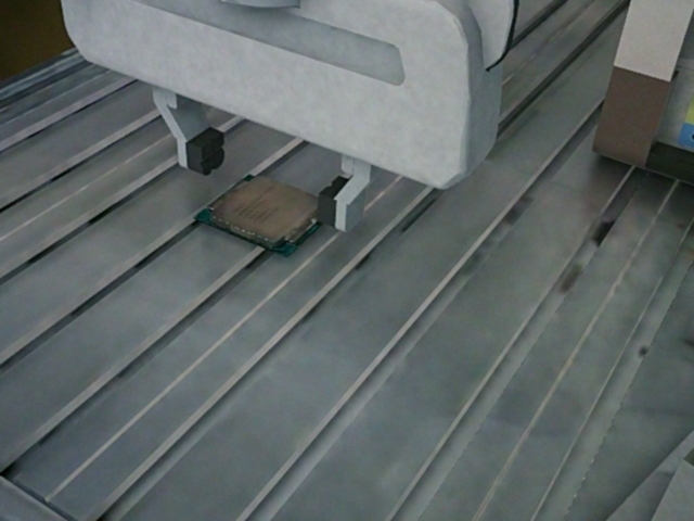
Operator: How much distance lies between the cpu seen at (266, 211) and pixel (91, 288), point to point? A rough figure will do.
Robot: My estimate is 0.09 meters.
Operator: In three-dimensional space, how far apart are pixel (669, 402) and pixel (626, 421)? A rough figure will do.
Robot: About 0.02 meters apart.
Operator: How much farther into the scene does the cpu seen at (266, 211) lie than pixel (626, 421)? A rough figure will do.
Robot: Around 0.08 meters, I think.
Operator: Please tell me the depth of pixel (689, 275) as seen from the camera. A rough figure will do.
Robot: About 0.40 meters.
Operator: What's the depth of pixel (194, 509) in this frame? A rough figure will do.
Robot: The camera is 0.28 meters from pixel (194, 509).
